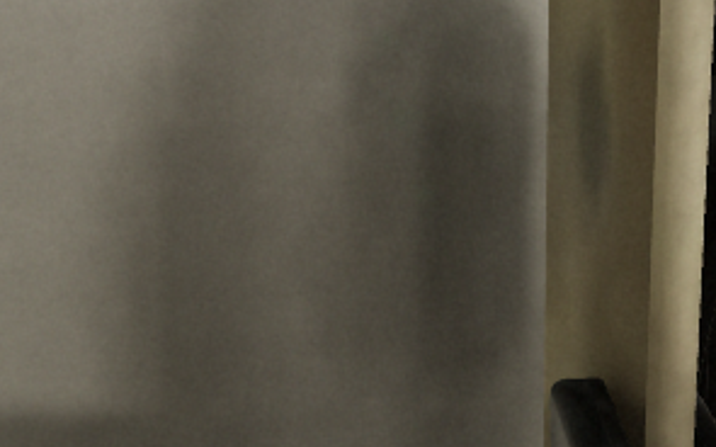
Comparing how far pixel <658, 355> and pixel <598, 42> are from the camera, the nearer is pixel <658, 355>.
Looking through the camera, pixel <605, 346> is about 16 cm away.
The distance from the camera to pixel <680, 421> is 14 cm.
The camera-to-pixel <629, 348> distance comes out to 16 cm.
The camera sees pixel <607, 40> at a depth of 15 cm.
